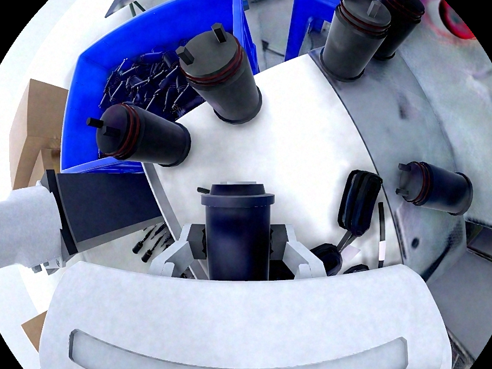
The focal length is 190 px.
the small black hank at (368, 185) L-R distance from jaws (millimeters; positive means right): 101
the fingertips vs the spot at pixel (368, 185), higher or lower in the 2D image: lower
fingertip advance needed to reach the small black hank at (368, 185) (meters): 0.020
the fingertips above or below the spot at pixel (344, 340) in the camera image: above
